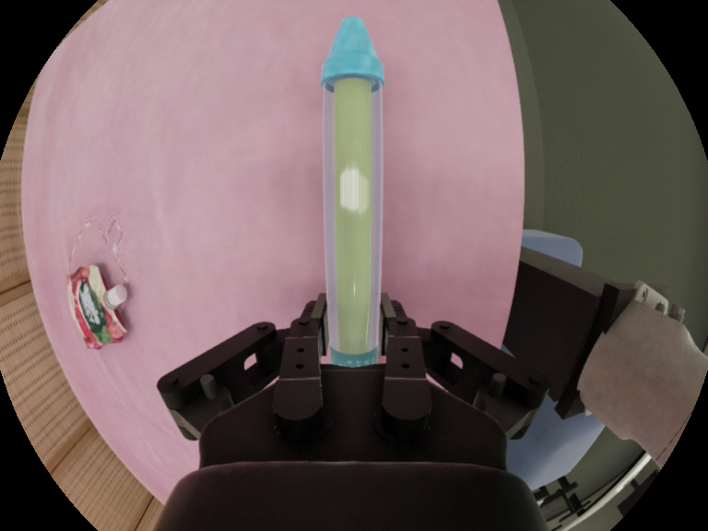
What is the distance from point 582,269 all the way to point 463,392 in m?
0.397

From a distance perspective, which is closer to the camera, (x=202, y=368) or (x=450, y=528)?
(x=450, y=528)

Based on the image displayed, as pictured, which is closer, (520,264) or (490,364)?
(490,364)

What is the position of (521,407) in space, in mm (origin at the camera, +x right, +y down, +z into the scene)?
(54, 46, 61)

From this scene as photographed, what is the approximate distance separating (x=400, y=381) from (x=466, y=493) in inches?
1.71

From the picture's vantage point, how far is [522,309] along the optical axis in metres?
0.317

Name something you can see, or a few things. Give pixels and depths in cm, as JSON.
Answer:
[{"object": "red food pouch", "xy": [90, 303], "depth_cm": 15.7}]

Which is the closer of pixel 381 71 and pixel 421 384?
pixel 421 384

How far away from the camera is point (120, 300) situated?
161mm

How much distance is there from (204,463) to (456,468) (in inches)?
2.15

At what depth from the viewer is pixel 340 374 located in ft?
0.253

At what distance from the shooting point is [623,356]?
13.5 cm

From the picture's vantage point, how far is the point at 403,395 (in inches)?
2.21

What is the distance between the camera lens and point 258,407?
0.060m

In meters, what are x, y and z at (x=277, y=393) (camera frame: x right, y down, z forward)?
(-0.019, 0.032, 0.056)

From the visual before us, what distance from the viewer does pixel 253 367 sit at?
10.6 cm

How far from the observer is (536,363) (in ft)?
0.864

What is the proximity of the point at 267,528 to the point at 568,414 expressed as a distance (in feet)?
1.171
